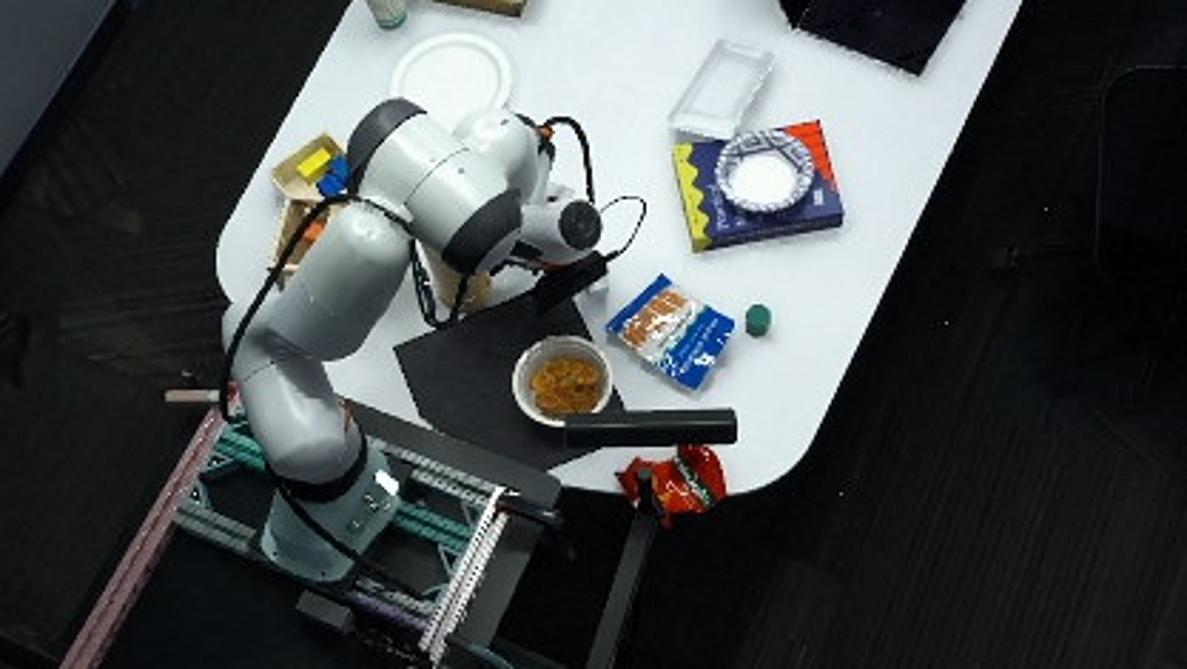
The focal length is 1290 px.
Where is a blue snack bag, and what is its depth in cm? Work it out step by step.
Pixel: (701, 331)
Endpoints: (629, 302), (717, 358)
Size in the image = √((717 - 629)² + (358 - 302)²) = 104 px
True size ≈ 17.3 cm
Distance = focal length × true size / size in the image = 1290 × 17.3 / 104 = 214.6 cm
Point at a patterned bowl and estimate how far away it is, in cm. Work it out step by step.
Pixel: (778, 166)
Endpoints: (714, 170), (814, 170)
Size in the image = 814 - 714 = 100 px
True size ≈ 15.5 cm
Distance = focal length × true size / size in the image = 1290 × 15.5 / 100 = 199.9 cm
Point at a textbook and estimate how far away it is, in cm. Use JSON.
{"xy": [826, 209], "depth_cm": 205.3}
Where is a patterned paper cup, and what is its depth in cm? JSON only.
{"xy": [388, 1], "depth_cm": 229.6}
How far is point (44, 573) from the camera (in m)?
2.897
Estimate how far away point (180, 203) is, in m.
3.234
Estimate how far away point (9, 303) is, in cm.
320.0
